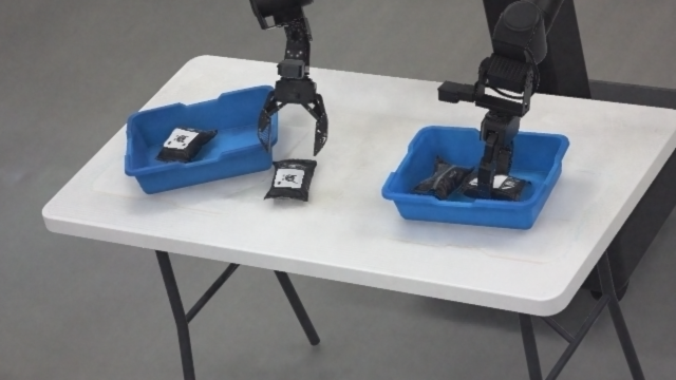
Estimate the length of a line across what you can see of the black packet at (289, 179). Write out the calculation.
Real span ≈ 7.6 cm
Edge pixels: (273, 176), (310, 185)
Apparent span = √((310 − 273)² + (185 − 176)²) = 38 px
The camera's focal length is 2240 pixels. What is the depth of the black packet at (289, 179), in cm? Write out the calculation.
Distance from the camera = focal length × real span / apparent span = 2240 × 7.6 / 38 = 448.0 cm
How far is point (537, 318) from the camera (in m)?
5.250
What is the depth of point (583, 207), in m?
4.273
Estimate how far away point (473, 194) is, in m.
4.340
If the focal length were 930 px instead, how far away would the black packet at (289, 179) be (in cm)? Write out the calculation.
Distance from the camera = focal length × real span / apparent span = 930 × 7.6 / 38 = 186.0 cm
